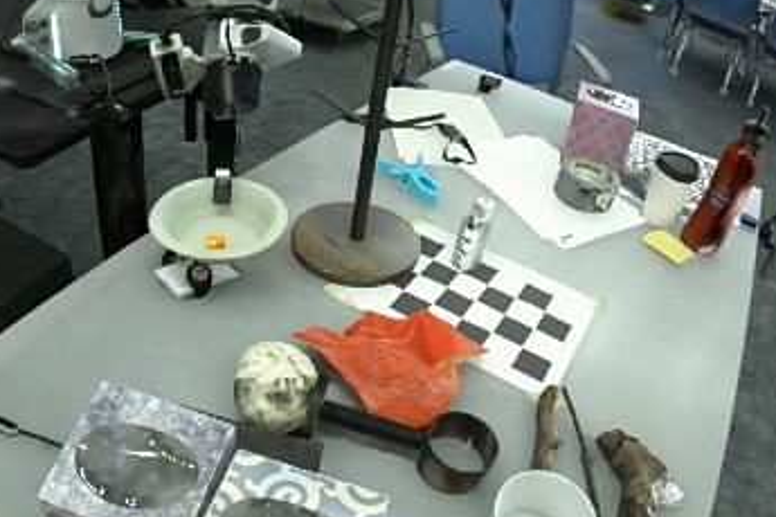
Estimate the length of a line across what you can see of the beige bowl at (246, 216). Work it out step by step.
Real size ≈ 15.8 cm
Edge pixels: (148, 221), (287, 221)
Apparent size = 287 - 148 = 139 px
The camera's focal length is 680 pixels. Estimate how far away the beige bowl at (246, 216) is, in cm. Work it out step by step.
Distance = focal length × real size / apparent size = 680 × 15.8 / 139 = 77.3 cm
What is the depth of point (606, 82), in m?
1.884
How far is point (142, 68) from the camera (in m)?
1.006
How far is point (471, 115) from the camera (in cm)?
125.3
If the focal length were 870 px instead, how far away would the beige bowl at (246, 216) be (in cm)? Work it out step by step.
Distance = focal length × real size / apparent size = 870 × 15.8 / 139 = 98.9 cm
